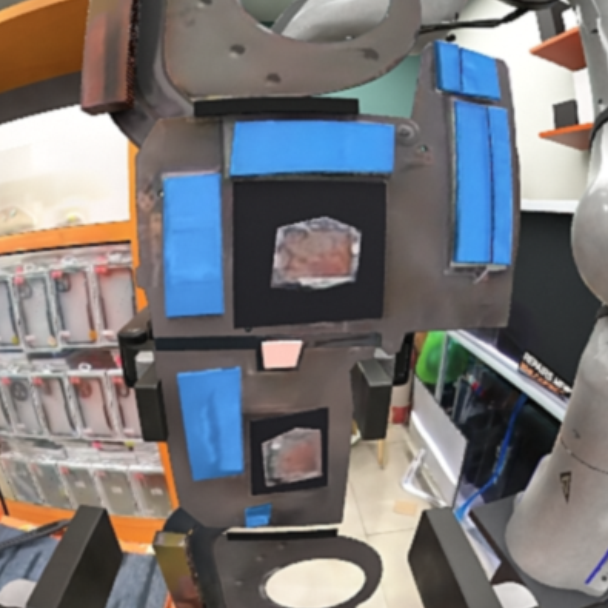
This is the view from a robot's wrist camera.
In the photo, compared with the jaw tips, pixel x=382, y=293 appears higher.
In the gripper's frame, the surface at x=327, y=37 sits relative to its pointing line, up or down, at 25.2 cm up.
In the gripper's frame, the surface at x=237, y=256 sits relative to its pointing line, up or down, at 7.2 cm up.
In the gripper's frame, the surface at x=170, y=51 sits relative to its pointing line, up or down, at 13.7 cm up.
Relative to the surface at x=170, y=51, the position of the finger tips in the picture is lower.
